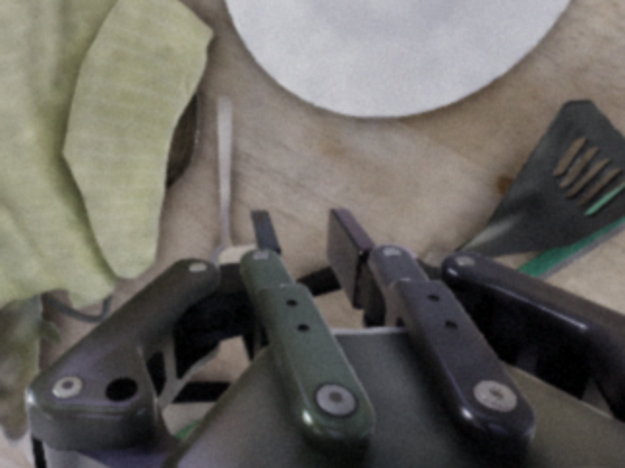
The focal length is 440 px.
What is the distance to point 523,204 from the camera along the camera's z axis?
25.7 centimetres

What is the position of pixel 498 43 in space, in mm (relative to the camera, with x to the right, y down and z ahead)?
(89, -96, 233)

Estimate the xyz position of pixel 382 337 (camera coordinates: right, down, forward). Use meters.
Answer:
(0.013, 0.022, 0.102)

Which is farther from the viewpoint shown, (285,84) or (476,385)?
(285,84)

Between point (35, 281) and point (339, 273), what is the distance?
23.6cm

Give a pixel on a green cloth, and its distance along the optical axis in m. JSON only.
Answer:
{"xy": [22, 130], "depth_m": 0.200}

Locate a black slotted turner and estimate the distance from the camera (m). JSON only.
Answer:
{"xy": [519, 231], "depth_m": 0.271}

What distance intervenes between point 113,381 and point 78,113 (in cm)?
19.0

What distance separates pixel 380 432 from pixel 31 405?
2.31 inches

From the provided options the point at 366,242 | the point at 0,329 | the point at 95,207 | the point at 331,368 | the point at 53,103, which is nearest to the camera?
the point at 331,368

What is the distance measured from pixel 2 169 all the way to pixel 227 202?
13.3 centimetres

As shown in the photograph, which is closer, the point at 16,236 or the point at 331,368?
the point at 331,368

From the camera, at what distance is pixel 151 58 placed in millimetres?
215

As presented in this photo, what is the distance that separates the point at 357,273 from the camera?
0.472ft

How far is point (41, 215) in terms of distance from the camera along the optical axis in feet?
0.778

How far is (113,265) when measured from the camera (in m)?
0.273

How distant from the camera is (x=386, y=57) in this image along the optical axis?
0.241m

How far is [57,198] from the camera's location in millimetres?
232

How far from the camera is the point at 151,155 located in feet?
0.806
